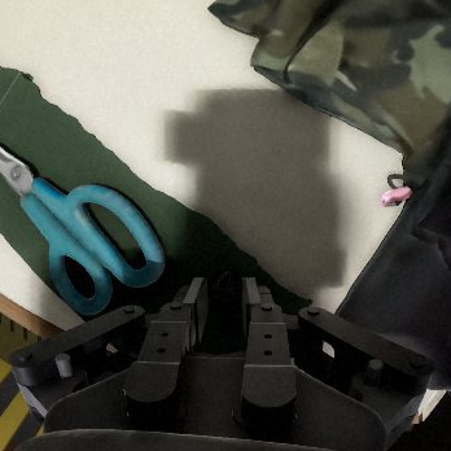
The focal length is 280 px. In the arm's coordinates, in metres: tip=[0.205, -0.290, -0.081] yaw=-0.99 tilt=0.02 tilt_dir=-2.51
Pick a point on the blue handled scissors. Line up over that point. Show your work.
Blue handled scissors: pixel (68, 217)
Where the gripper would land: (225, 289)
Error right in the image ≈ -0.095 m
Error up in the image ≈ 0.043 m
Image right, in the arm's axes = (cos(yaw), sin(yaw)) = (cos(-0.99), sin(-0.99)) = (0.549, -0.836)
Image up, in the arm's axes = (-sin(yaw), cos(yaw)) = (0.836, 0.549)
Move = error right × image right + error up × image up = -0.095 × (0.549, -0.836) + 0.043 × (0.836, 0.549) = (-0.016, 0.103) m
Target = tip + move = (0.205, -0.290) + (-0.016, 0.103) = (0.189, -0.187) m
Distance to move = √((-0.016)² + 0.103²) = 0.104 m
Lined up already (within 0.02 m)? 0.104 ≥ 0.02, so no
